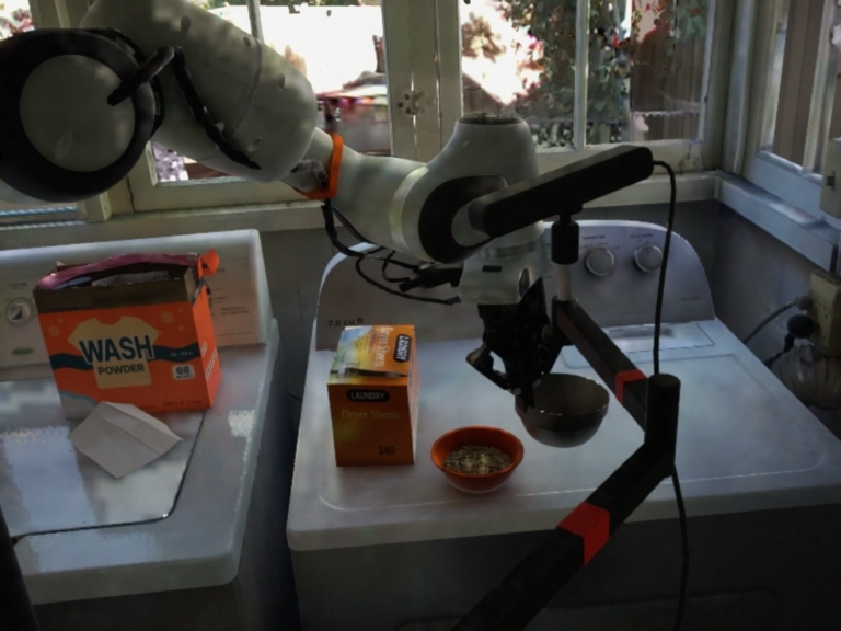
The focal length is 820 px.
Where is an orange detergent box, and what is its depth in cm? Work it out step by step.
Pixel: (170, 337)
Endpoints: (50, 362), (212, 328)
Size in the image = √((212 − 50)² + (362 − 328)²) = 166 px
Physical size ≈ 23.7 cm
Depth = focal length × physical size ÷ size in the image = 820 × 23.7 ÷ 166 = 117.1 cm
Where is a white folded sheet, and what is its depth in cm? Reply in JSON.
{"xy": [105, 431], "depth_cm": 119.9}
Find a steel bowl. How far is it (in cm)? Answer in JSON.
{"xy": [549, 423], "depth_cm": 97.5}
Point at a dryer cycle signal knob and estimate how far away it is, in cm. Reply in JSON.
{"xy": [648, 264], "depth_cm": 145.2}
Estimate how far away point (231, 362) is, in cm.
142.0
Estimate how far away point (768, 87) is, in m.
1.536
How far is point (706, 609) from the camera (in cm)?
105.9
